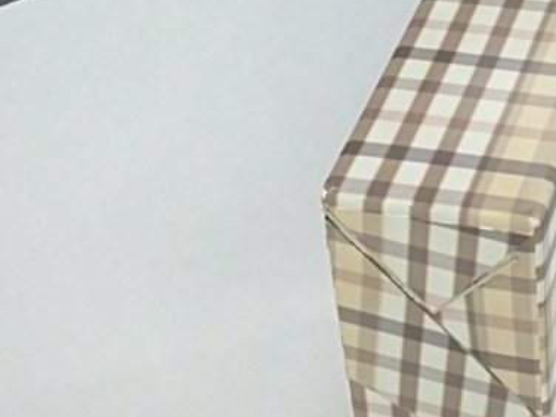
Which one is closer to the lens, the beige plaid box at <525, 37> or the spot at <203, 268>, in this image?
beige plaid box at <525, 37>
Of the spot at <478, 215> and the spot at <323, 178>, which sits deeper in the scene?
spot at <323, 178>
Is the separation between the spot at <394, 17> and the camera under 0.9 m?
yes
What's the spatial distance between the spot at <394, 17> and the spot at <395, 283> in m? Digits only.
0.215
Distance of the spot at <395, 283> from the lens in m? Digits only.
0.211
Is the spot at <190, 179> in excess of 0.49 m from the lens?
no
